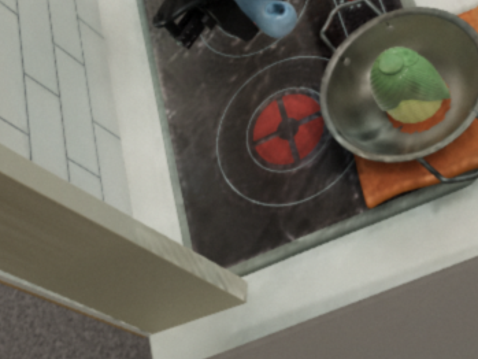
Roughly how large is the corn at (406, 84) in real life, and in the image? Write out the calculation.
Real span: about 3.8 cm
Edges: (382, 109), (429, 61)
Apparent span = sqrt((429 - 382)^2 + (109 - 61)^2) = 67 px
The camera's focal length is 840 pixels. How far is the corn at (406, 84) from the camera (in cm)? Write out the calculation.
Depth = focal length * real span / apparent span = 840 * 3.8 / 67 = 47.6 cm
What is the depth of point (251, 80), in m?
0.580
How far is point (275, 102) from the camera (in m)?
0.562
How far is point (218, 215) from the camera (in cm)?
55.0
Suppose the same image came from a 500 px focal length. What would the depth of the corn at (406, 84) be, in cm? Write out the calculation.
Depth = focal length * real span / apparent span = 500 * 3.8 / 67 = 28.4 cm
